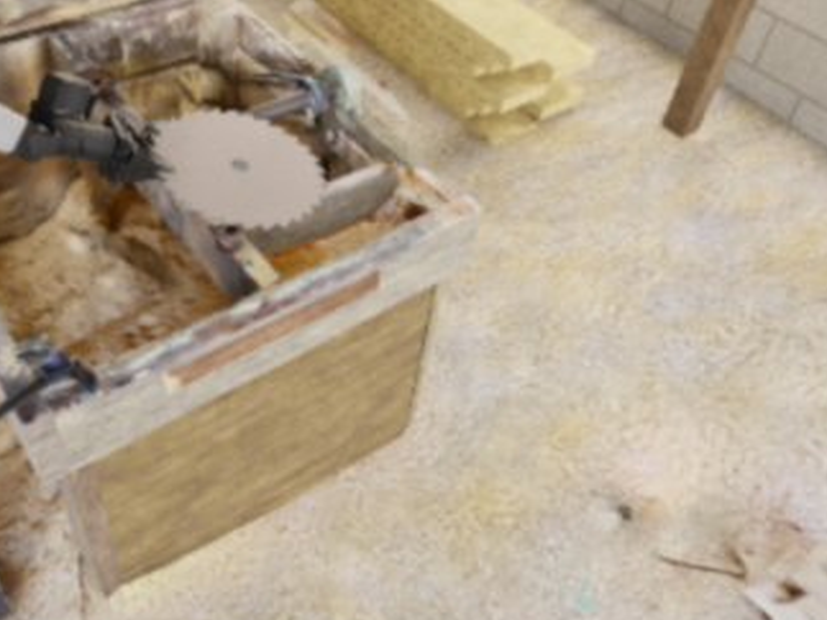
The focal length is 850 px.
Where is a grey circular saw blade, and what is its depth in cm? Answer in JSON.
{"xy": [224, 195], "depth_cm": 136.2}
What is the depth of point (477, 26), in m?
2.616
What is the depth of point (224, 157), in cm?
143.0
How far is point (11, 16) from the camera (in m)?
1.712
